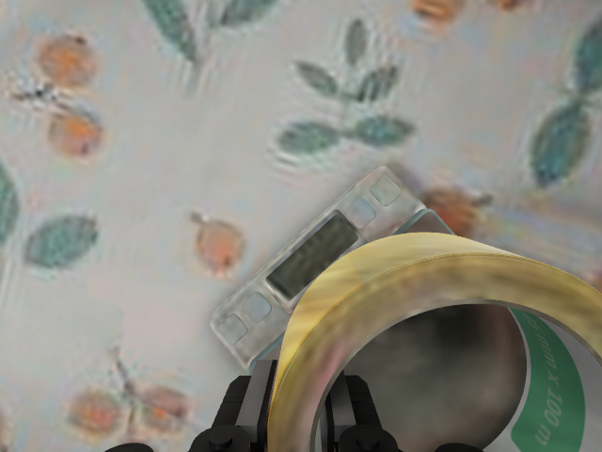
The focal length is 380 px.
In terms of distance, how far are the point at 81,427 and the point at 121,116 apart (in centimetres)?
13.9

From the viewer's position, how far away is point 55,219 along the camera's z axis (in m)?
0.165

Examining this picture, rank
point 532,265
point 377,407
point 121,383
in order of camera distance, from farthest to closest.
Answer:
1. point 121,383
2. point 377,407
3. point 532,265

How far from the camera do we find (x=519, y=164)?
6.32 inches

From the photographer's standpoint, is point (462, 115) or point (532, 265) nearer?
point (532, 265)

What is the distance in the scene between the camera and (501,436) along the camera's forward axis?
13.4 centimetres

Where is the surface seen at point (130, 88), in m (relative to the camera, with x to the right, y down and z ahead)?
(-0.072, -0.058, 0.161)

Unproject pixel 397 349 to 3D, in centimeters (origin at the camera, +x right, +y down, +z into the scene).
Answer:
(3.8, 4.8, 14.6)

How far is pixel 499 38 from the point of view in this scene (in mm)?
157

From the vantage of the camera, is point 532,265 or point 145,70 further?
point 145,70

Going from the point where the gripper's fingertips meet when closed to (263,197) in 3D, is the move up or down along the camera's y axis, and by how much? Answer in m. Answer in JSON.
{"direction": "up", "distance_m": 0.066}

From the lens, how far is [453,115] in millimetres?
160

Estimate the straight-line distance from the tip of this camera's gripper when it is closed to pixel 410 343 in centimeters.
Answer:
5.4

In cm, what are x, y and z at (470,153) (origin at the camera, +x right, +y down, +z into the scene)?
(7.3, -3.1, 16.1)

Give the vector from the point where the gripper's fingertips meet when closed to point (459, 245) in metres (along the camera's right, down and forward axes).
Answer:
(0.043, -0.048, -0.018)

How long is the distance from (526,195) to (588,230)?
3.2 centimetres

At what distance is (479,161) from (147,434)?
19.0 centimetres

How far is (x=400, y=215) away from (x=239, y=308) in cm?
7.6

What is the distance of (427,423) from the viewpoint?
148mm

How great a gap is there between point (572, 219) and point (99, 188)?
0.206 meters

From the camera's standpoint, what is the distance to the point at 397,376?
147 millimetres

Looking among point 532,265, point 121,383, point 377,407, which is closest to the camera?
point 532,265

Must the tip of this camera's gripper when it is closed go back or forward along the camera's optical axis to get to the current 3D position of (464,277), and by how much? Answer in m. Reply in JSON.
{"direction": "back", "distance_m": 0.029}

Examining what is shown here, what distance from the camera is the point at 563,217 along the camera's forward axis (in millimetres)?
162

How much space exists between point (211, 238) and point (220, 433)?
0.315 ft

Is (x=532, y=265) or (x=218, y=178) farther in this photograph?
(x=218, y=178)

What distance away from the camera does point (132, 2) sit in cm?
15.8
